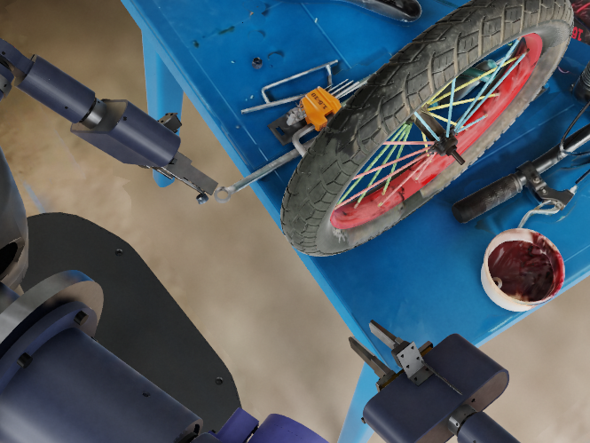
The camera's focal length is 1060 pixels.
Q: In this image, is the bicycle wheel near x=540, y=42 over 80 centimetres away from the camera?
A. Yes B. No
A: A
Q: Which one is deeper in the image, point x=399, y=426 or point x=144, y=367?
A. point x=144, y=367 B. point x=399, y=426
A: A
Q: Would you say point x=420, y=72 lies more than 60 centimetres from where the camera is?
A. No B. Yes
A: B
Q: Tell me the distance from the camera to point x=152, y=101.
A. 195.0 centimetres B. 108.4 centimetres
A: A
Q: How far does the camera sit from point x=307, y=177?
A. 25.1 centimetres B. 112.2 centimetres C. 53.0 centimetres
A: B
